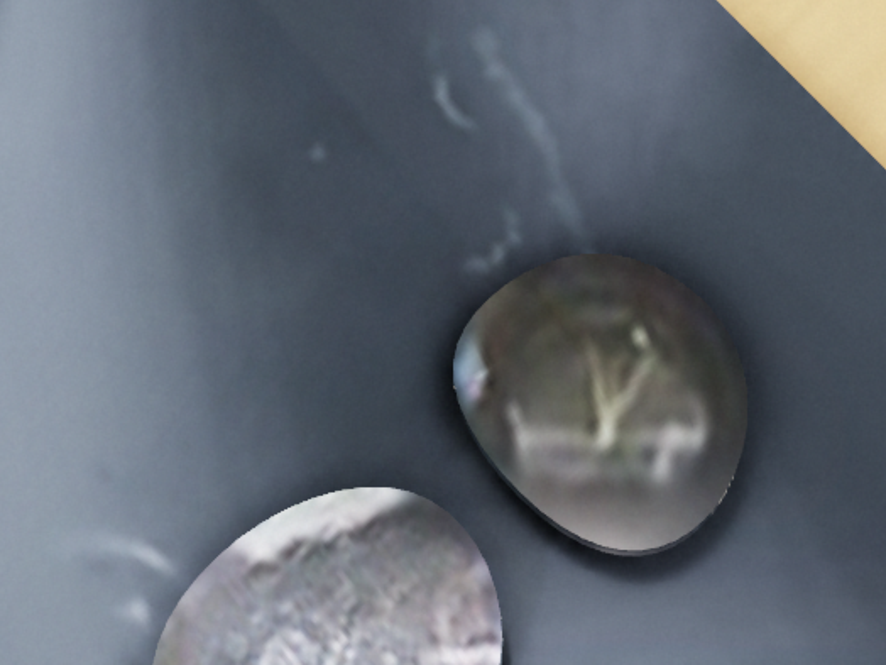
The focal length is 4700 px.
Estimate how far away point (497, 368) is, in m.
0.535
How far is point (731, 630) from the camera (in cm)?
54.0
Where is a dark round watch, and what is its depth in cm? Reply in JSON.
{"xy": [650, 428], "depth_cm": 53.5}
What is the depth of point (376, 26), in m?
0.550
